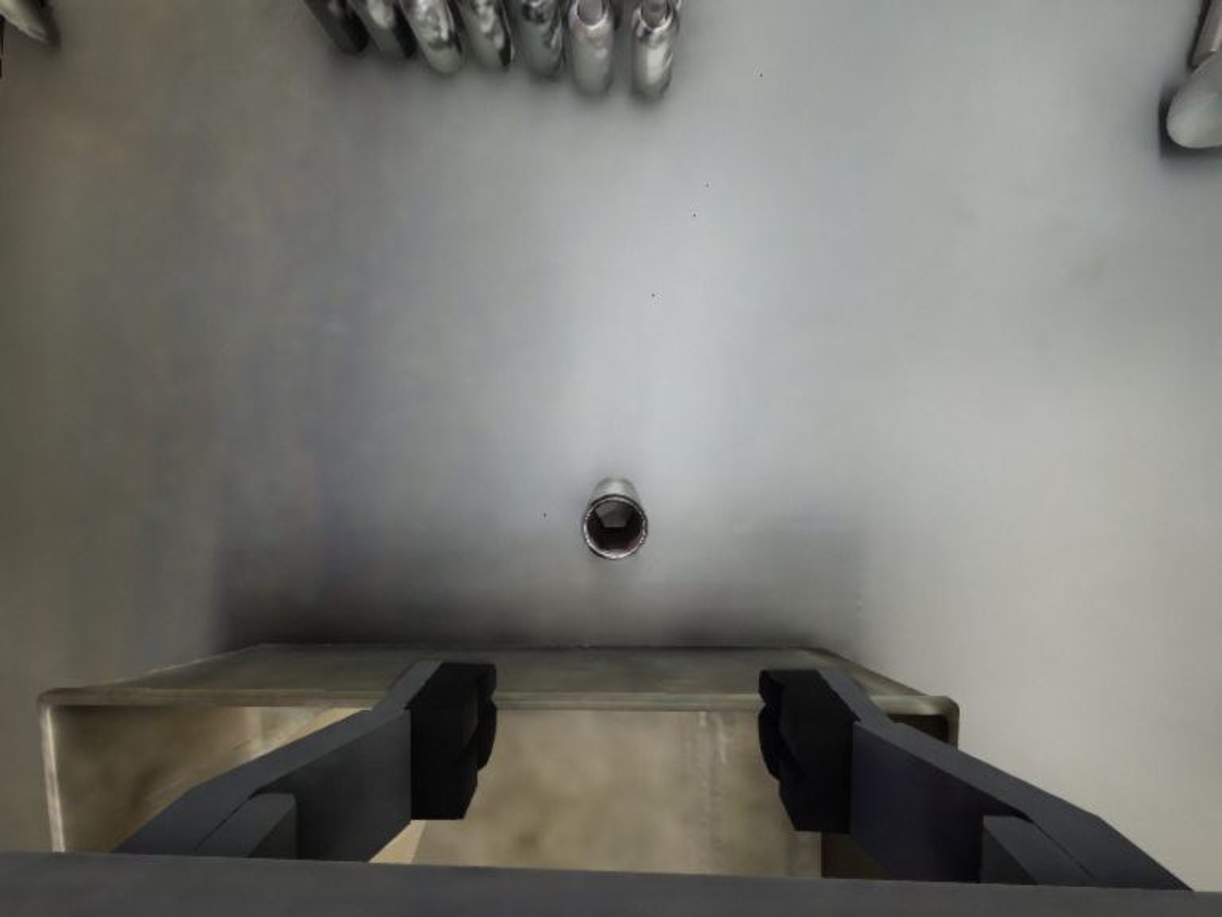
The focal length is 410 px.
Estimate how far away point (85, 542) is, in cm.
16.0
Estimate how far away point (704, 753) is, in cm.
15.4
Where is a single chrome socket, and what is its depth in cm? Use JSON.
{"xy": [614, 519], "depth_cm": 13.0}
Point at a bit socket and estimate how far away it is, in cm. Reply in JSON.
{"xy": [583, 27], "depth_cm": 12.4}
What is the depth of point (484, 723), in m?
0.076
